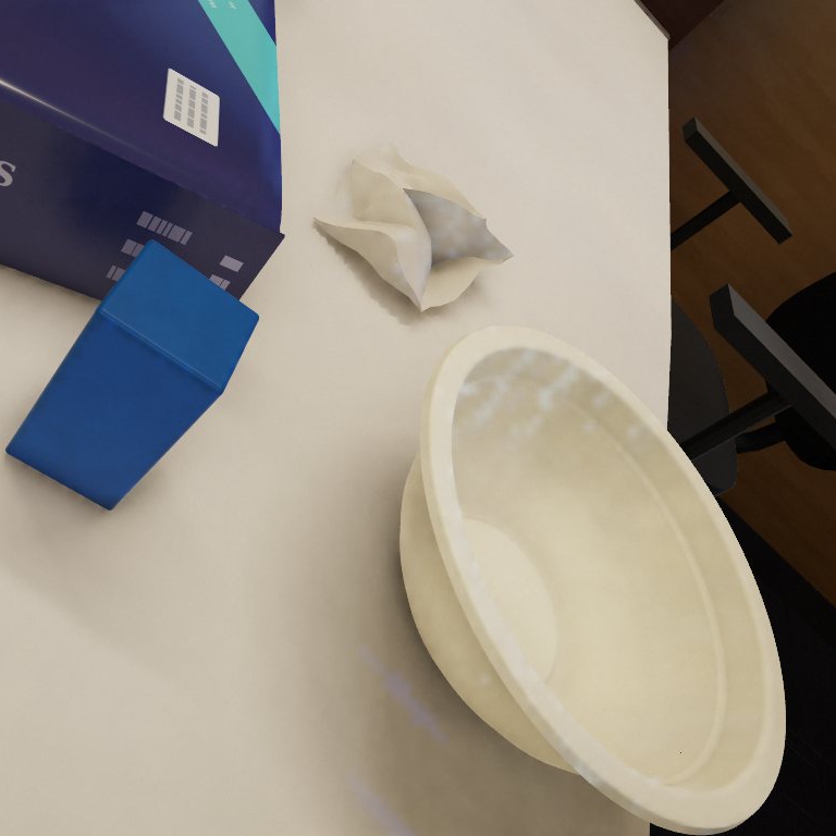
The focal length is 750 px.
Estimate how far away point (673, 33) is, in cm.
130.3
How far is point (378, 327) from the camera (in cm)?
30.9
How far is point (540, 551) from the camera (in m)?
0.293
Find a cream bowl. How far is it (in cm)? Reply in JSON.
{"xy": [553, 492], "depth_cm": 29.5}
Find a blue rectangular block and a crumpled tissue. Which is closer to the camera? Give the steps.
Blue rectangular block: pixel (172, 320), depth ≈ 15.6 cm
Crumpled tissue: pixel (408, 209), depth ≈ 33.2 cm
Compare the depths: 15.6 < 33.2
Closer to the camera: blue rectangular block
